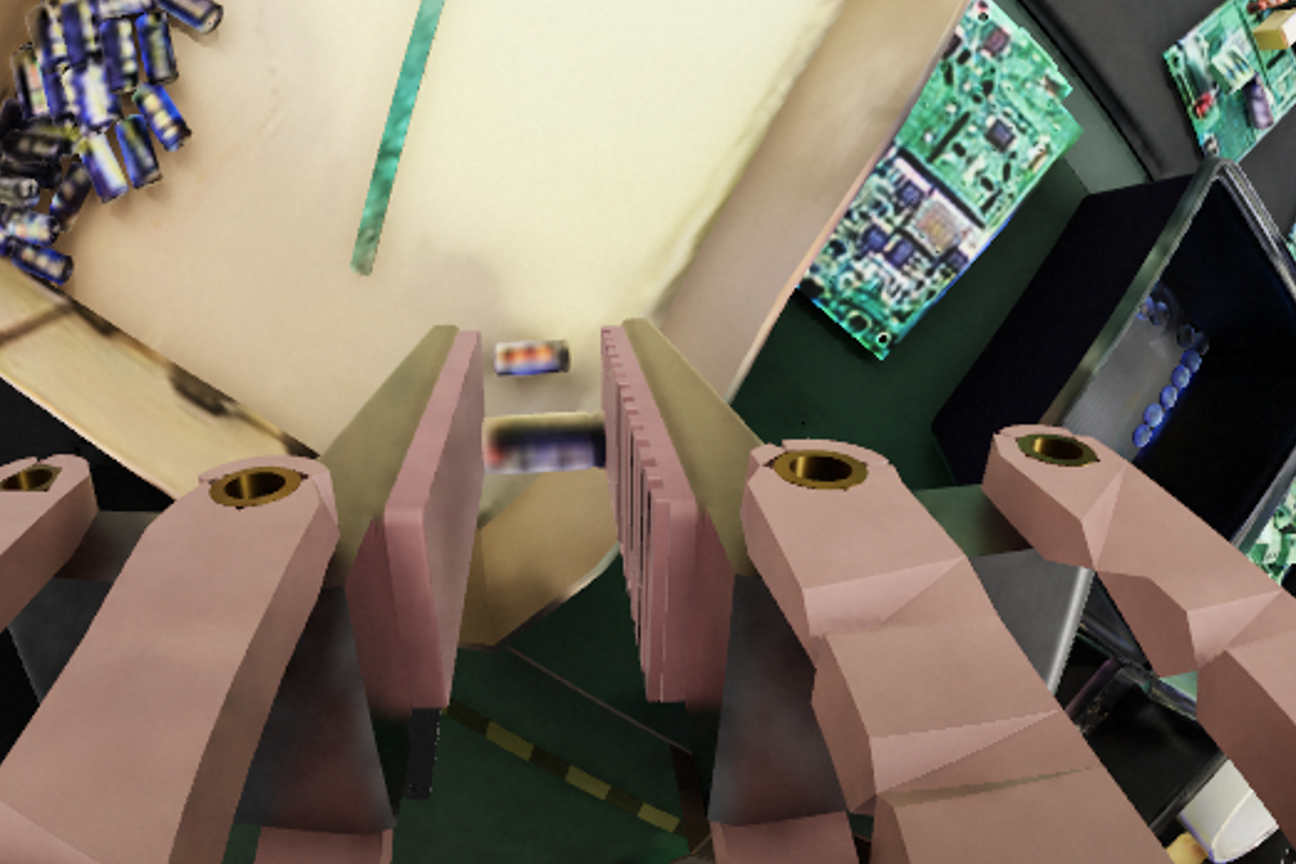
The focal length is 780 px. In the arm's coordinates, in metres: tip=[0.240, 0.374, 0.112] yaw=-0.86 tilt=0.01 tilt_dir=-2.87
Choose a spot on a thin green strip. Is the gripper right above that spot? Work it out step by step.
Thin green strip: at (405, 105)
Where the gripper would land: (544, 284)
Gap right in the image ~ -0.031 m
Gap up in the image ~ 0.045 m
Image right, in the arm's axes = (cos(yaw), sin(yaw)) = (cos(-0.86), sin(-0.86)) = (0.652, -0.758)
Image up, in the arm's axes = (-sin(yaw), cos(yaw)) = (0.758, 0.652)
Move = gap right * image right + gap up * image up = -0.031 * (0.652, -0.758) + 0.045 * (0.758, 0.652) = (0.014, 0.053) m
Goal = tip + move = (0.240, 0.374) + (0.014, 0.053) = (0.254, 0.427) m
Distance to move = sqrt(0.014**2 + 0.053**2) = 0.055 m
Lined up (within 0.02 m)? 0.055 >= 0.02, so no
